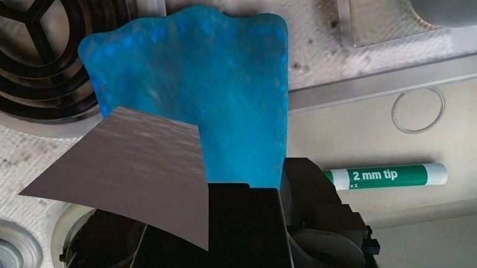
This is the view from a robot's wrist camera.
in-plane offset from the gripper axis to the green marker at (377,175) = 118 millimetres to the right, then 62 millimetres down
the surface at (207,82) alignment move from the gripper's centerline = 10 millimetres to the left, then 36 millimetres up
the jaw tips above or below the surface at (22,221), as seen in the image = above
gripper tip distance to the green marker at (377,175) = 162 millimetres
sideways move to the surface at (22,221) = 145 millimetres to the left
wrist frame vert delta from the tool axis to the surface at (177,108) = 23 millimetres up
